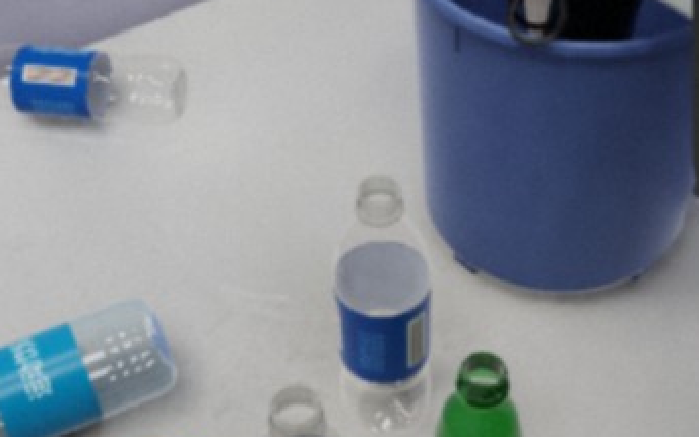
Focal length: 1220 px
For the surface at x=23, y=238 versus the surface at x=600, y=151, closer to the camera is the surface at x=600, y=151.
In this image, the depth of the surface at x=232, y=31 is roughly 119 cm.
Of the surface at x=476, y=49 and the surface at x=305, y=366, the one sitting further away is the surface at x=305, y=366.
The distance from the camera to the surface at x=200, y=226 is 102 cm.
